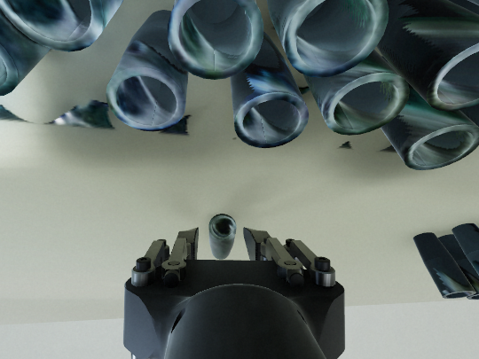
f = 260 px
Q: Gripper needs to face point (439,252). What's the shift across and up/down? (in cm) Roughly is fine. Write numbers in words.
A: Right by twenty centimetres and down by two centimetres
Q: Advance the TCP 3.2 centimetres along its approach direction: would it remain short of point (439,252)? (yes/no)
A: No
